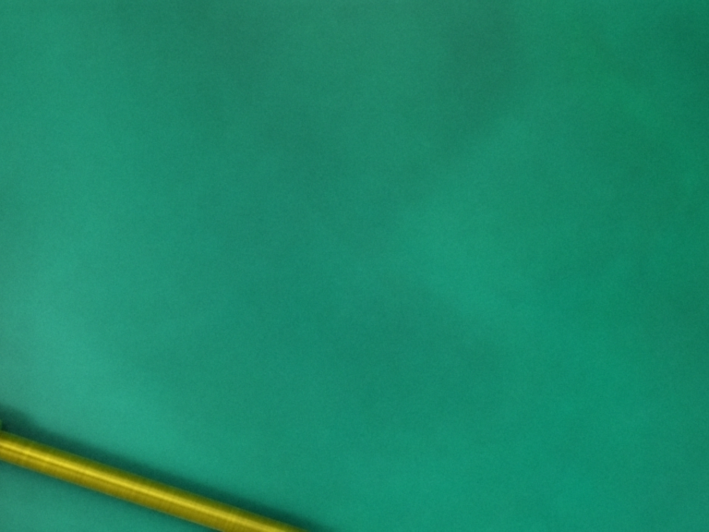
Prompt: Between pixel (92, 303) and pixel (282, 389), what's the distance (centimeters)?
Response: Around 4.7 cm, point to point.

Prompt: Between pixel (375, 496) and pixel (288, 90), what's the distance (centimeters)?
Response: Around 9.6 cm, point to point.

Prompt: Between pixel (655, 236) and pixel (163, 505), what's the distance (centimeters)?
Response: Around 12.9 cm, point to point.

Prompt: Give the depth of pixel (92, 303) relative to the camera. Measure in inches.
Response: Pixel (92, 303) sits about 8.6 in away.

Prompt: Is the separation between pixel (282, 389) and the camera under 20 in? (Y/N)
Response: Y

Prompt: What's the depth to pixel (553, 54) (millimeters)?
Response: Close to 222 mm.

